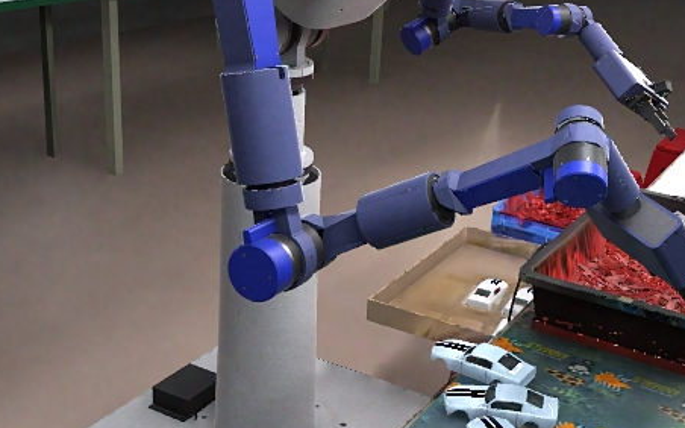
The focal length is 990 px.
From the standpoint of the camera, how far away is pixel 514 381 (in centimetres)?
117.4

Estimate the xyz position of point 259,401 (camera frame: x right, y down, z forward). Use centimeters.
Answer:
(-14.0, 31.9, 170.2)

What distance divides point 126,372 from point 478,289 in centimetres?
102.4

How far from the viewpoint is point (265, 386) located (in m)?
1.692

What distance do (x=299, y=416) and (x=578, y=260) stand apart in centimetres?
58.7

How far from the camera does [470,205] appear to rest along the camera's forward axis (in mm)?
1067

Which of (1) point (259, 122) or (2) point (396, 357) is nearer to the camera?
(1) point (259, 122)

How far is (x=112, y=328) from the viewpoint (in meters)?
2.792

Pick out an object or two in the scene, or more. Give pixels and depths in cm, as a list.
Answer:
- black tray (632,324): 124.2 cm

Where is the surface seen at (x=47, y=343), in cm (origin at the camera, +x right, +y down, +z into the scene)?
(-77.7, 34.4, 269.9)

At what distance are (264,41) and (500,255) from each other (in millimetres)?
1269

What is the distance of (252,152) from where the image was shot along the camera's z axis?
106.8 cm

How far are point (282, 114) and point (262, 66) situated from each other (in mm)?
54

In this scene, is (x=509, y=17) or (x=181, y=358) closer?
(x=509, y=17)

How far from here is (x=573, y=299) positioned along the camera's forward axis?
50.19 inches

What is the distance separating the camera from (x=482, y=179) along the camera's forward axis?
1038 mm

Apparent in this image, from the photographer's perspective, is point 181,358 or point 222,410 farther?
point 181,358

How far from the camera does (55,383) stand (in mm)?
2519
